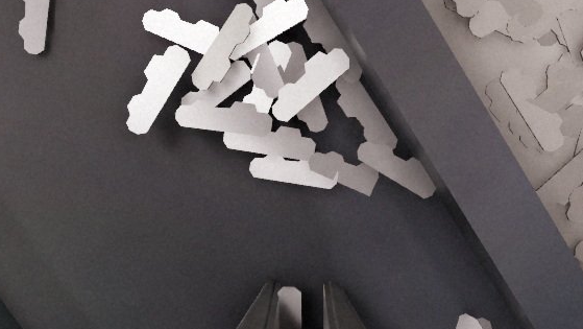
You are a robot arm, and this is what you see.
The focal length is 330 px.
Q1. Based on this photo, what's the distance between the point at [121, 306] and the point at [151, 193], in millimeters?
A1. 23 mm

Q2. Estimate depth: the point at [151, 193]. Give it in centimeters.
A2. 6.4 cm

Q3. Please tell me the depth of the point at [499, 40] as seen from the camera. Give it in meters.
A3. 0.054 m

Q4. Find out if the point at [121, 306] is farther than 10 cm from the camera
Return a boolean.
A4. false

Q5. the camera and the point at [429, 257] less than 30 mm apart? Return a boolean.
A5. false

